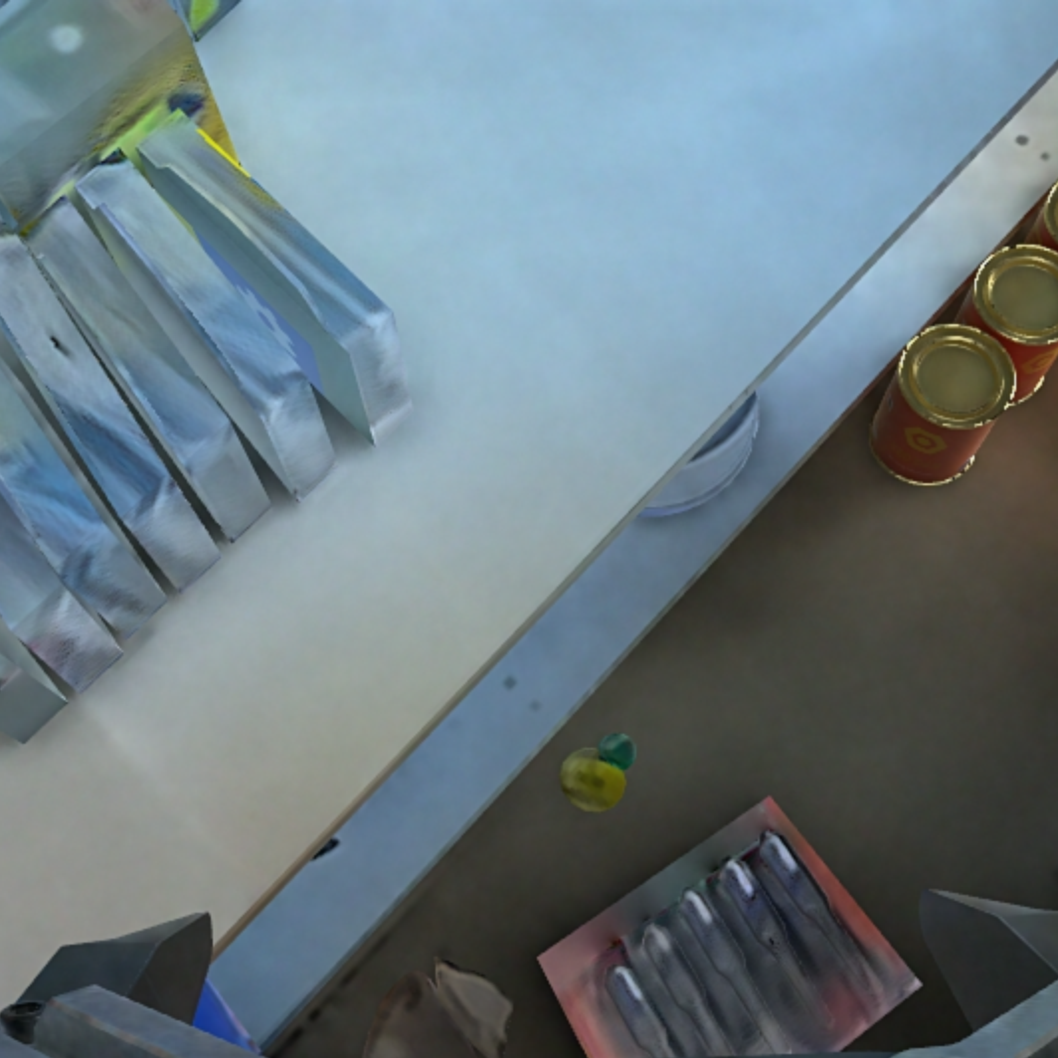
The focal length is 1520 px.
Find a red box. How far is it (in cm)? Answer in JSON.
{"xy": [659, 973], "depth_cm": 65.0}
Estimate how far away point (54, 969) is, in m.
0.177
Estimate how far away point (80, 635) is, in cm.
34.1
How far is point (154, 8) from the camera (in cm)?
34.2
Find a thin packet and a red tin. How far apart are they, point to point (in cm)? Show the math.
Thin packet: pixel (179, 297), depth ~ 34.0 cm
Red tin: pixel (967, 366), depth ~ 72.6 cm
Difference in the image plane ~ 29.8 cm
Depth difference = 72.6 - 34.0 = 38.6 cm
Total distance = sqrt(difference in the image plane**2 + depth difference**2) = sqrt(29.8**2 + 38.6**2) = 48.8 cm
